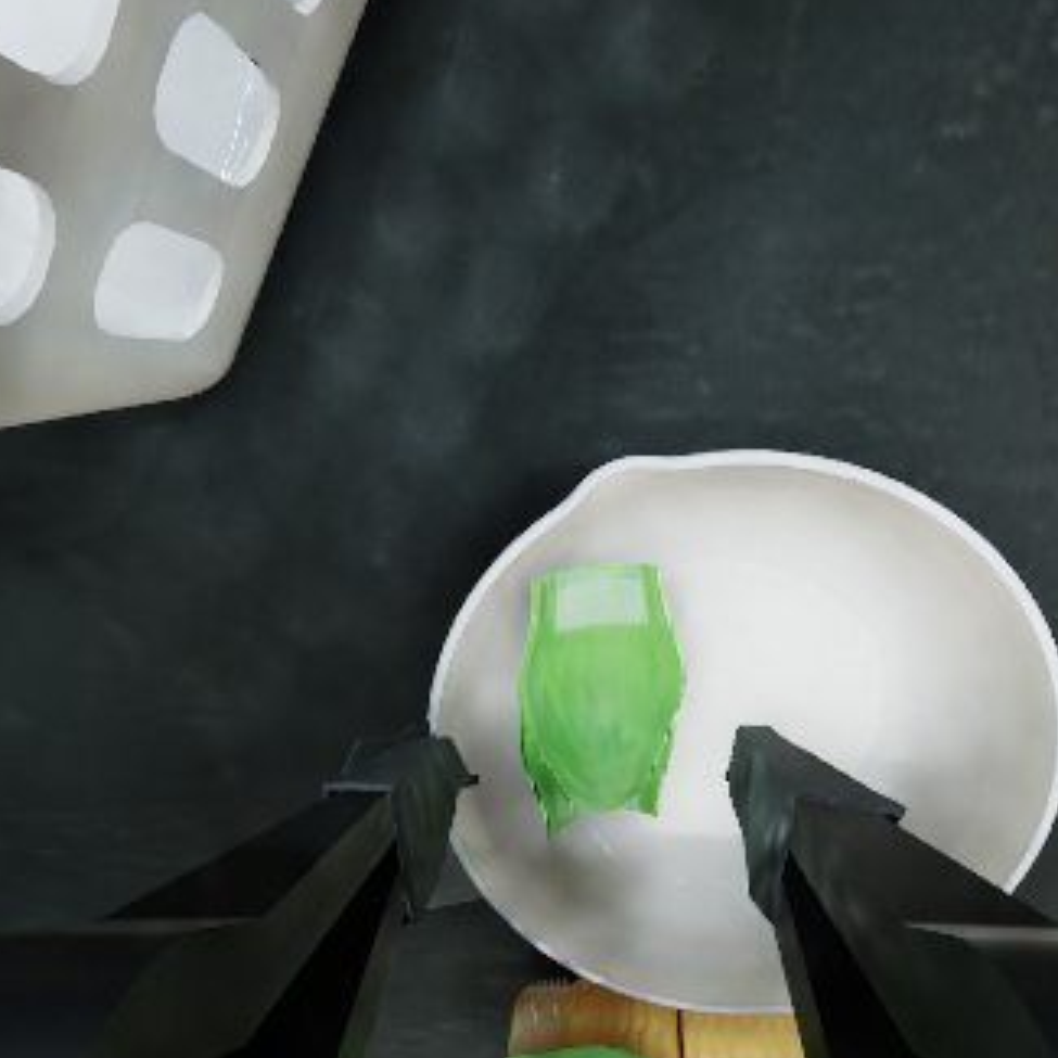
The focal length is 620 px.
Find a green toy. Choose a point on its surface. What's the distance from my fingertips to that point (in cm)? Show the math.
Where the fingertips would meet: at (600, 756), depth ~ 11.8 cm
Green toy: at (594, 724), depth ~ 13.9 cm
Ahead = object depth - fingertip depth = 13.9 - 11.8 = 2.1 cm
Right of the fingertips ~ -0.1 cm
Down from the fingertips ~ 0.0 cm
Total distance = sqrt(ahead**2 + right**2 + down**2) = sqrt(2.1**2 + (-0.1)**2 + 0.0**2) = 2.1 cm
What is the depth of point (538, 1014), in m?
0.146
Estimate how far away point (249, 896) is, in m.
0.063
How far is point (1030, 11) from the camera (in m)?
0.108
